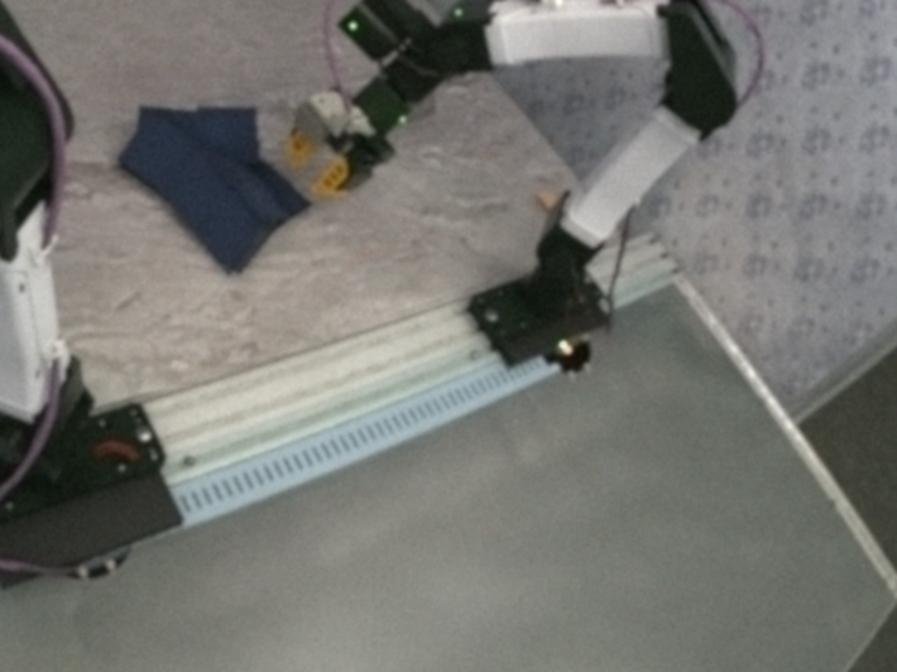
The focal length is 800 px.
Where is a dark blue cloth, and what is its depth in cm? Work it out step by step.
Location: (186, 169)
Edges: (158, 107), (277, 228)
Apparent size = sqrt((277 - 158)^2 + (228 - 107)^2) = 170 px
Real size: about 20.7 cm
Depth = focal length * real size / apparent size = 800 * 20.7 / 170 = 97.4 cm
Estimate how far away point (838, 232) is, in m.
0.928
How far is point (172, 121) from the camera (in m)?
0.943
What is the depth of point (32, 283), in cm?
45.8
